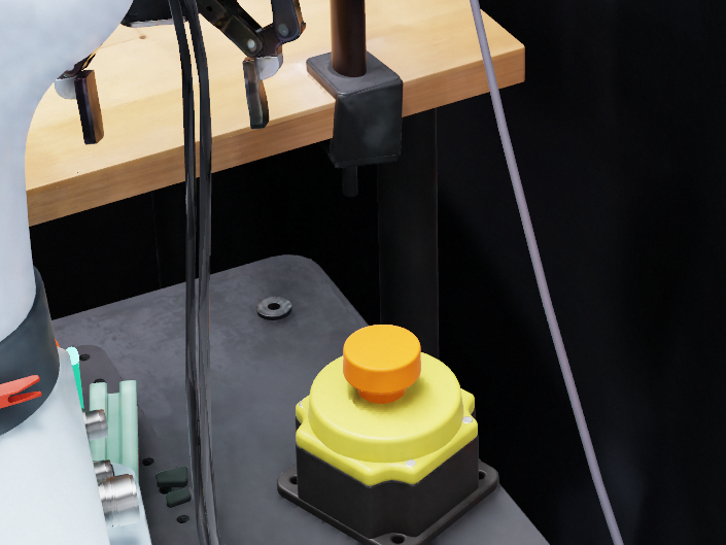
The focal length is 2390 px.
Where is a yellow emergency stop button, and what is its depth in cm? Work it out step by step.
Position in the image: (421, 461)
Edges: (312, 385), (466, 512)
Size in the image = √((466 - 312)² + (512 - 385)²) = 200 px
True size ≈ 10.3 cm
Distance = focal length × true size / size in the image = 2390 × 10.3 / 200 = 123.1 cm
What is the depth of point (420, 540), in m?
1.208
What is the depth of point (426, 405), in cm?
121.1
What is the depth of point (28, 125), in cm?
103.8
